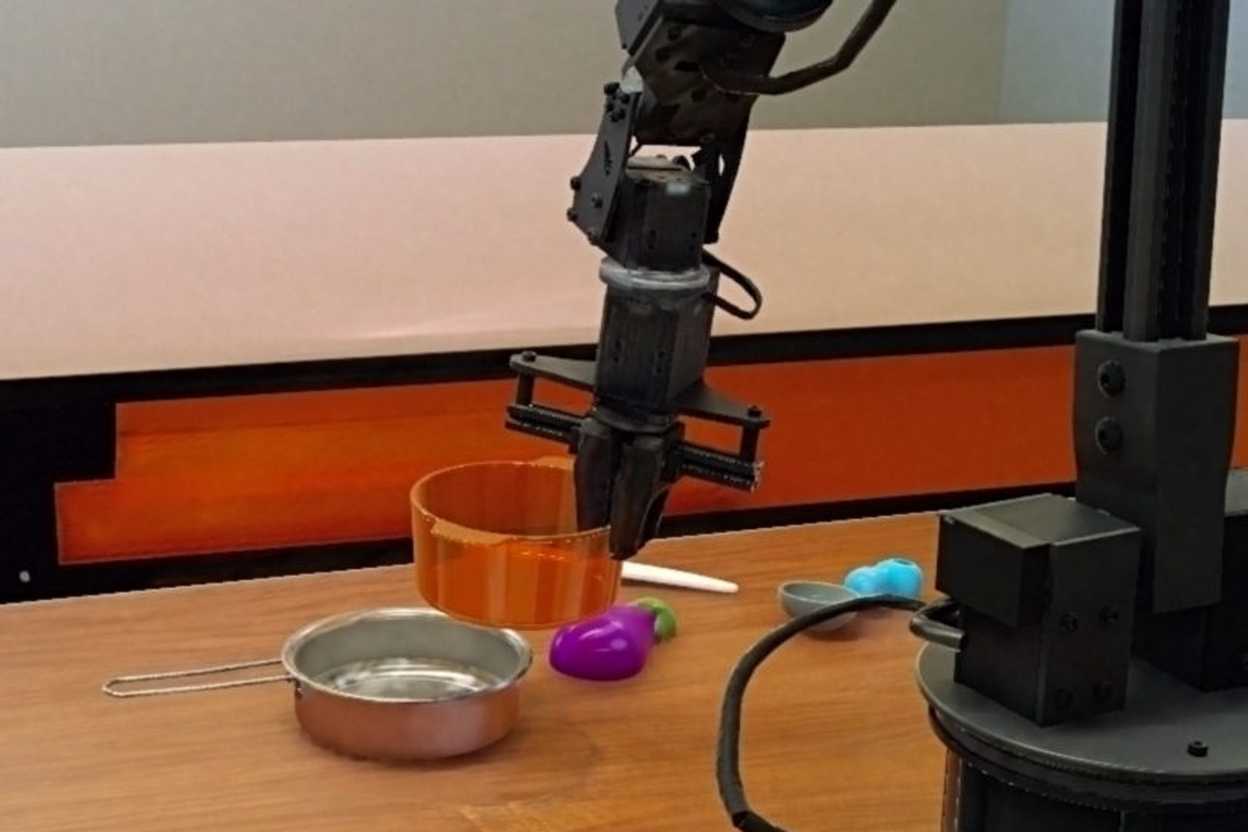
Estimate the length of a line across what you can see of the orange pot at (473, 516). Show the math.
Physical span ≈ 7.5 cm
Edge pixels: (413, 554), (608, 538)
Span in pixels = √((608 - 413)² + (554 - 538)²) = 196 px
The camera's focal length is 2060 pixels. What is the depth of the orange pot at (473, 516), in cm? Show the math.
Distance = focal length × physical span / span in pixels = 2060 × 7.5 / 196 = 78.8 cm
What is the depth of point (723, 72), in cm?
66.4
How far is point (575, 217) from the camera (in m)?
0.755
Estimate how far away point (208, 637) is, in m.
0.904
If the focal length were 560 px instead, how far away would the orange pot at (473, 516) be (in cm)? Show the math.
Distance = focal length × physical span / span in pixels = 560 × 7.5 / 196 = 21.4 cm
